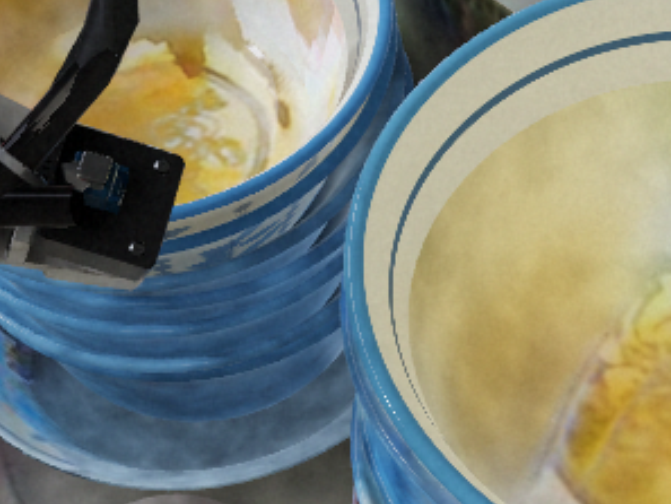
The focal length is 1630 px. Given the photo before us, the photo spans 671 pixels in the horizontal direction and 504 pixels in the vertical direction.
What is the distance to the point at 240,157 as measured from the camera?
2.204 ft

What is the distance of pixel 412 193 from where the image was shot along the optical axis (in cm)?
46.2

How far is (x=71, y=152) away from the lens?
0.395 metres

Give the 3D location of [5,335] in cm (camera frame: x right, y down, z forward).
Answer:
(-15.6, 4.0, 77.7)

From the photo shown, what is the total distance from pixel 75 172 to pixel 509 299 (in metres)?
0.184

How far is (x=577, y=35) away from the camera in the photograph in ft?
1.590

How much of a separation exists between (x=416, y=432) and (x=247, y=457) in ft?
1.143

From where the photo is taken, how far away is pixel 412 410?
412 mm

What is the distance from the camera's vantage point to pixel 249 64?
69.5 cm

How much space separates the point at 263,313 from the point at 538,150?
168 mm

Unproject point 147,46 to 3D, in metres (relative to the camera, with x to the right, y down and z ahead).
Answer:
(-0.081, -0.088, 0.706)

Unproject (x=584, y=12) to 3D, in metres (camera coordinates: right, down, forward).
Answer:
(0.074, -0.071, 0.483)

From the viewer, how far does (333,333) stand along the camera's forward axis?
692 mm

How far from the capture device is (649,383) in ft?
1.663

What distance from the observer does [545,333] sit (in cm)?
51.5
